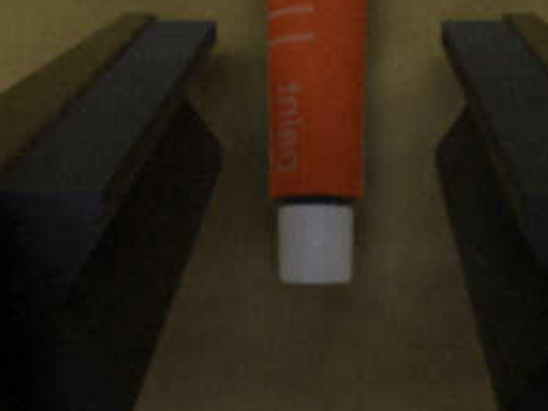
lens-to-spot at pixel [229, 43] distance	14.8 cm
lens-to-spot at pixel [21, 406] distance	7.1 cm
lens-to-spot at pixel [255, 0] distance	14.8 cm
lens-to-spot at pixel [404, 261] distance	14.2 cm
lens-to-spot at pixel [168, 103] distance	8.8 cm
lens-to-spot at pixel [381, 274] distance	14.2 cm
